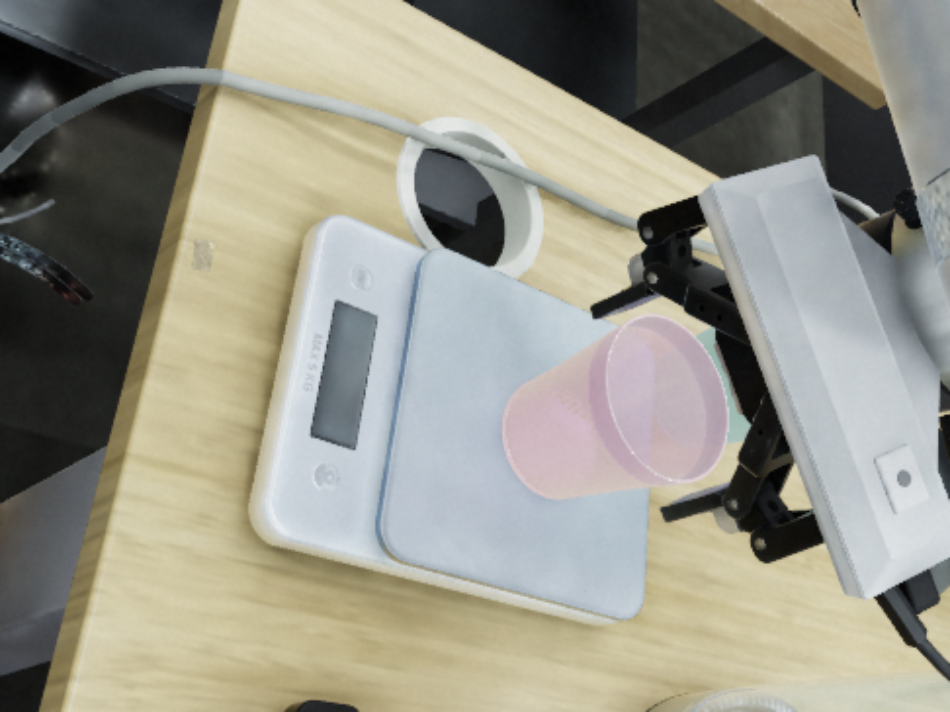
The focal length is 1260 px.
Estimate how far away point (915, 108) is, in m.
0.314
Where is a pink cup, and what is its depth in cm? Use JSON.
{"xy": [563, 431], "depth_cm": 54.4}
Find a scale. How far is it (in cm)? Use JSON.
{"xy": [417, 478], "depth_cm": 54.1}
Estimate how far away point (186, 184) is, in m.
0.549
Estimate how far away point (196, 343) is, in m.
0.518
